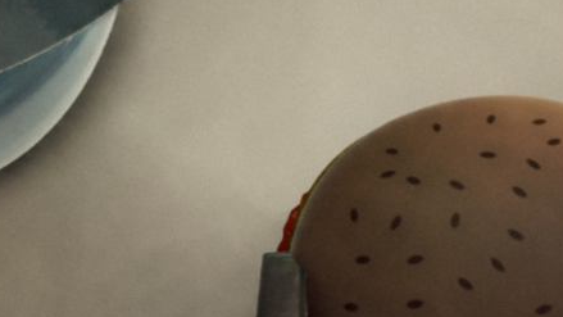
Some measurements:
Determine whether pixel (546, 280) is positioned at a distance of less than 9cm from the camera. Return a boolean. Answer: False
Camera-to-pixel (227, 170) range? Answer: Around 25.6cm.
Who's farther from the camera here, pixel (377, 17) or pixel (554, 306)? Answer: Pixel (377, 17).
